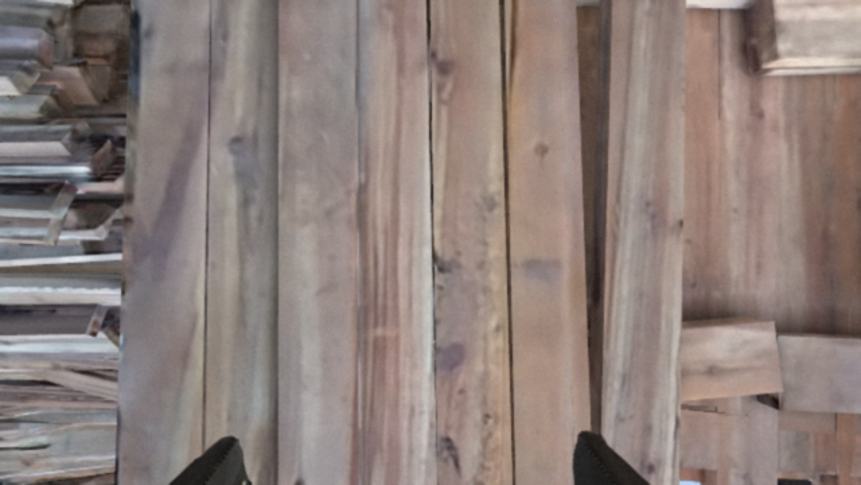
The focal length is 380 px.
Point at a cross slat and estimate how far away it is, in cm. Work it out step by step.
Pixel: (721, 357)
Opposite edges: (725, 317), (732, 395)
Size in the image = √((732 - 725)² + (395 - 317)²) = 78 px
Actual size ≈ 6.0 cm
Depth = focal length × actual size / size in the image = 380 × 6.0 / 78 = 29.2 cm
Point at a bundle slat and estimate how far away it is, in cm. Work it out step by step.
Pixel: (308, 104)
Opposite edges: (278, 242), (359, 242)
Size in the image = 359 - 278 = 81 px
Actual size ≈ 5.6 cm
Depth = focal length × actual size / size in the image = 380 × 5.6 / 81 = 26.3 cm
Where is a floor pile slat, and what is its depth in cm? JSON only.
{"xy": [12, 295], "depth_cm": 52.3}
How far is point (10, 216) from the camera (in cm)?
46.0
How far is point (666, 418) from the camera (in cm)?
26.9
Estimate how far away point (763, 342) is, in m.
0.296
